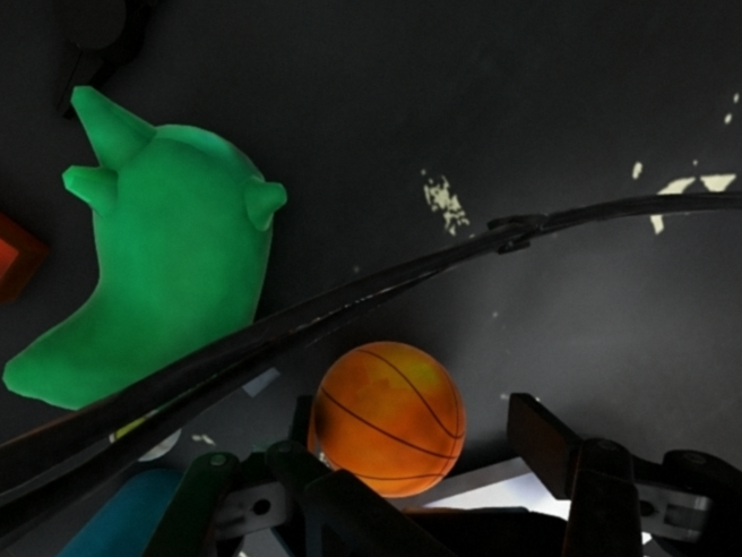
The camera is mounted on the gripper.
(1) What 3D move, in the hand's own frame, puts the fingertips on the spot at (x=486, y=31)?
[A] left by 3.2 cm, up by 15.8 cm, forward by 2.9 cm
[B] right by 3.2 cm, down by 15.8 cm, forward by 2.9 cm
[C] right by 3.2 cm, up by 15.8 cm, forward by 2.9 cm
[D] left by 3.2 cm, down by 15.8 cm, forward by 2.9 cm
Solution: [C] right by 3.2 cm, up by 15.8 cm, forward by 2.9 cm
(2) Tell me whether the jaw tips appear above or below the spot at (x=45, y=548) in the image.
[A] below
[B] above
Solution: [B] above
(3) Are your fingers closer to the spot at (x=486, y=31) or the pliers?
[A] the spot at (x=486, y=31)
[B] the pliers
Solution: [A] the spot at (x=486, y=31)
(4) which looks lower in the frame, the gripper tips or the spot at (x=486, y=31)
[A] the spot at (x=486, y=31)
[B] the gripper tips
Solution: [B] the gripper tips
